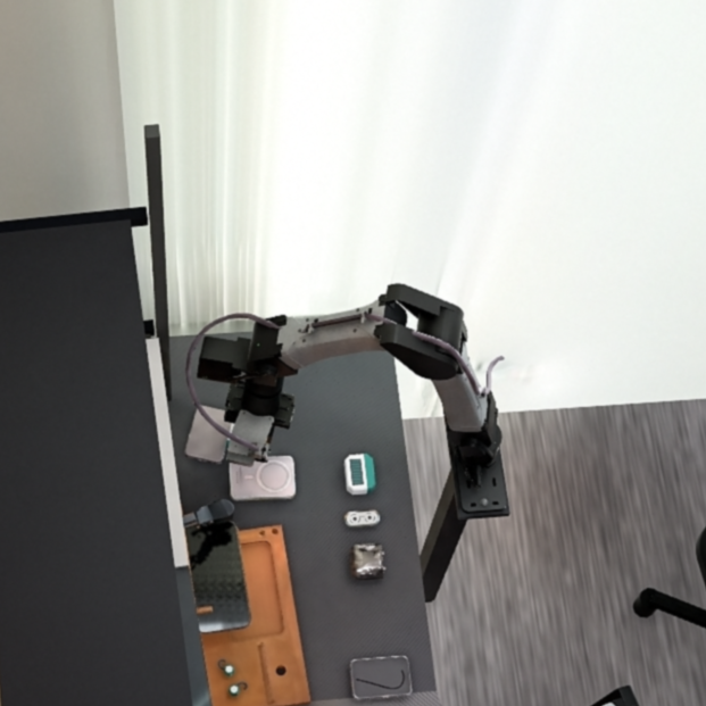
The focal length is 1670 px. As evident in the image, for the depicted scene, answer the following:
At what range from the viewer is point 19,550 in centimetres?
191.6

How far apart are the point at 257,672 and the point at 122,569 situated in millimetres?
577

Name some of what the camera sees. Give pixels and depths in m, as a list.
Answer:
- grey rectangular case [387, 681]: 2.451 m
- white teal block [363, 467]: 2.579 m

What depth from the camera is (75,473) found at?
6.437 feet

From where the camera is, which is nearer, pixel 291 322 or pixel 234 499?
pixel 291 322

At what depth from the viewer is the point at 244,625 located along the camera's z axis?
239.5 cm

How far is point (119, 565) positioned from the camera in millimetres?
1918

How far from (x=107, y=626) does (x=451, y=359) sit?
0.626 meters

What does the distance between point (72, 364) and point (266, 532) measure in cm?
60.7

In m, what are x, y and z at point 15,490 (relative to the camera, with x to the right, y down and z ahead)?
(-0.394, 0.160, 1.947)

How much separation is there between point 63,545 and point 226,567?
53.7 centimetres

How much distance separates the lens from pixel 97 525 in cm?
193.6

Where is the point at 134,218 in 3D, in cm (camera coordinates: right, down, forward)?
(-27.7, -17.0, 211.8)

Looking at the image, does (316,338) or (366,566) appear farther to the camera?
(366,566)

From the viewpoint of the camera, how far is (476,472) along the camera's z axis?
2.575 metres

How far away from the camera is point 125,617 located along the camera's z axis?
189.2 centimetres

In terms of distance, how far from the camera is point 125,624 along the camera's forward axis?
1889 mm

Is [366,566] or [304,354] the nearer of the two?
[304,354]
